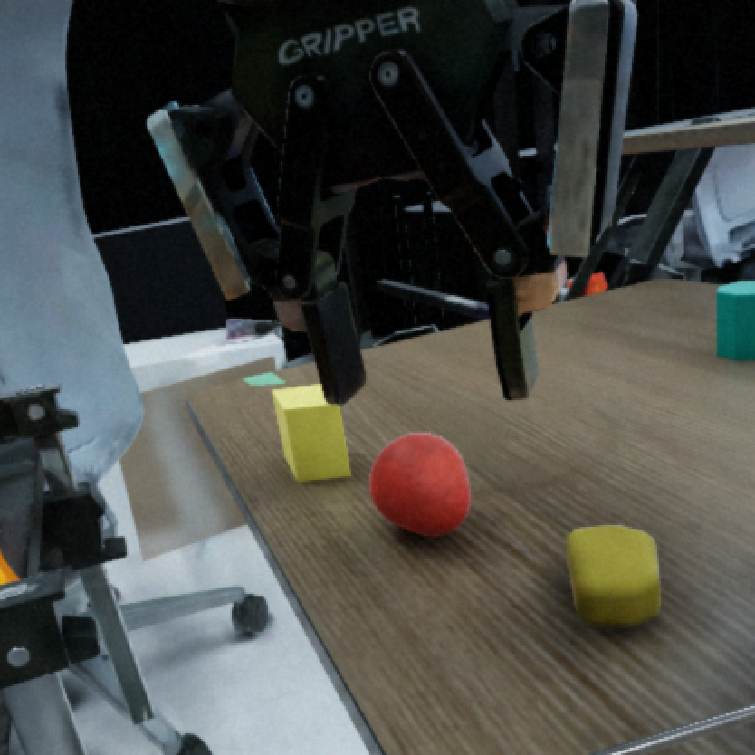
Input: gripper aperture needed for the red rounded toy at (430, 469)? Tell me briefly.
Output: The physical width of the red rounded toy at (430, 469) comes out to 4.0 centimetres.
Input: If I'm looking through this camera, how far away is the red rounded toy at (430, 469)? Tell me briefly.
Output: Measured from the camera, the red rounded toy at (430, 469) is 30.2 centimetres away.
